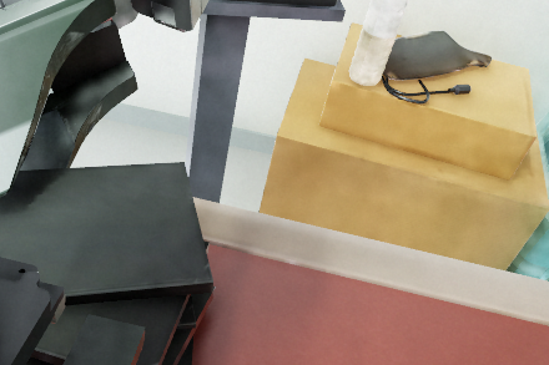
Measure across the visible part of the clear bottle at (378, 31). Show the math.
Physical size ≈ 5.9 cm
Edge pixels: (363, 27), (395, 37)
Apparent size = √((395 - 363)² + (37 - 27)²) = 34 px
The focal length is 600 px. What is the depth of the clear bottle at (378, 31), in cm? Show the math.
Distance = focal length × physical size / apparent size = 600 × 5.9 / 34 = 104.1 cm
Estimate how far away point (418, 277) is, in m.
0.359
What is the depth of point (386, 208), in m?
1.222
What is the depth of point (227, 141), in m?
0.679
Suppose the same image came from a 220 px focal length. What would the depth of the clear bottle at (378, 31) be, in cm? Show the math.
Distance = focal length × physical size / apparent size = 220 × 5.9 / 34 = 38.2 cm
